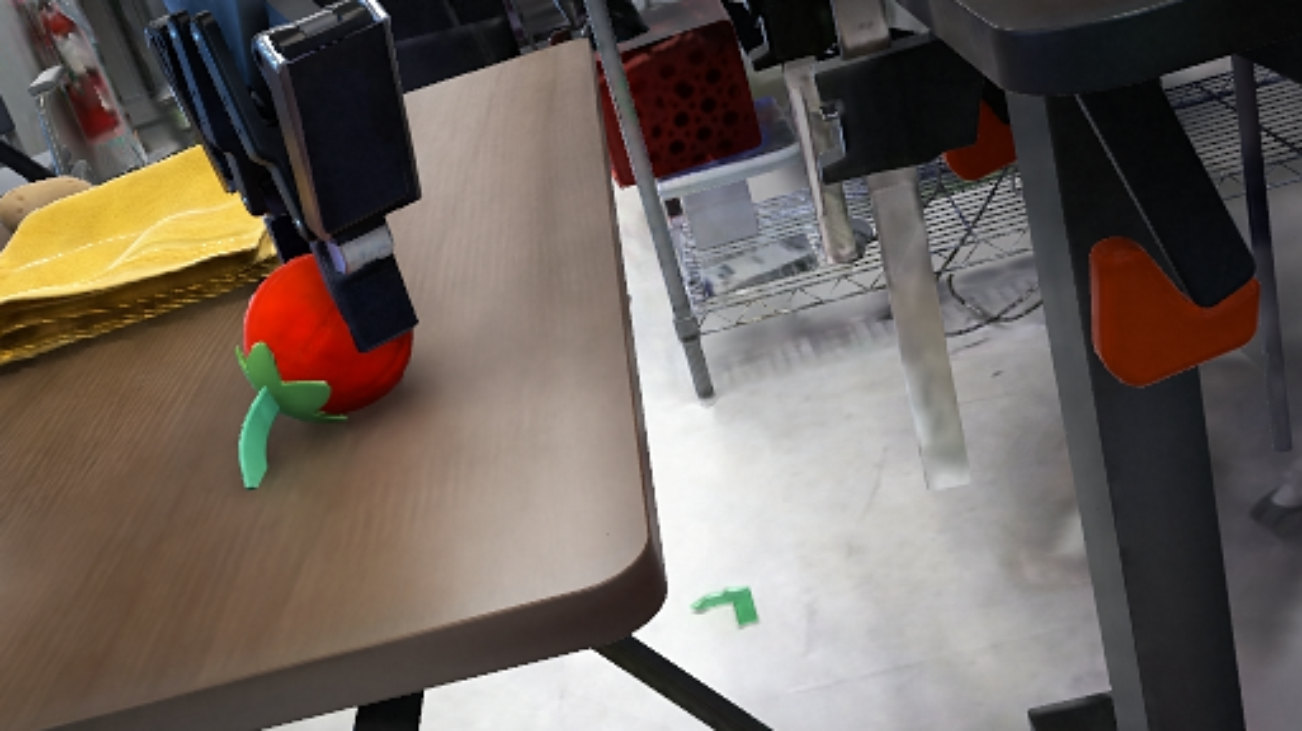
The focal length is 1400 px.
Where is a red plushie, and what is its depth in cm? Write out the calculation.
Location: (293, 338)
Opposite edges: (250, 299), (337, 420)
Span in the image = √((337 - 250)² + (420 - 299)²) = 149 px
Actual span ≈ 4.5 cm
Depth = focal length · actual span / span in the image = 1400 · 4.5 / 149 = 42.3 cm
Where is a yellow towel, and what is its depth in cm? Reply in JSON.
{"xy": [171, 204], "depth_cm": 69.8}
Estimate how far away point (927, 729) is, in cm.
126.4
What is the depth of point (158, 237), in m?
0.63
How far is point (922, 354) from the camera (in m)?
0.55
